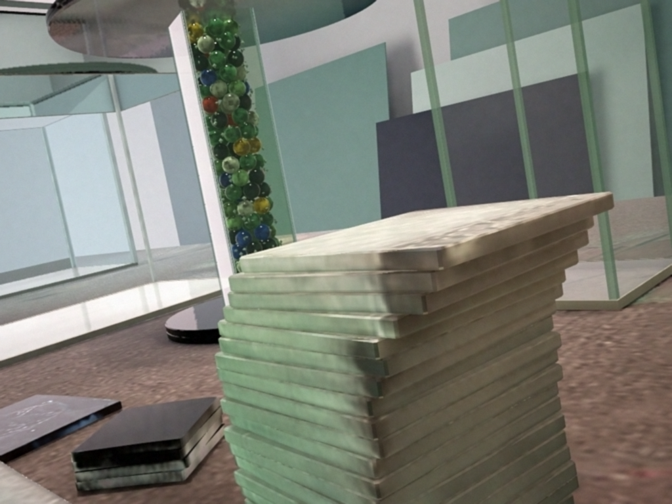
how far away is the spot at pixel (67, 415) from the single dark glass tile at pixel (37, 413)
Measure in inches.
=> Best guess: 1.1 inches.
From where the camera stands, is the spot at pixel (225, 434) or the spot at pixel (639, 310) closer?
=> The spot at pixel (225, 434), I think.
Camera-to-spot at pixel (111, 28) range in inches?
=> Its depth is about 22.0 inches.
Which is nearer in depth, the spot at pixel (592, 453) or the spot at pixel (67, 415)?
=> Pretty sure it's the spot at pixel (592, 453).
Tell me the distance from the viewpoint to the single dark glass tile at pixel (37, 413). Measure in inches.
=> Maybe 16.0 inches.
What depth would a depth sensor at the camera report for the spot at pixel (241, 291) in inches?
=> Around 6.8 inches.
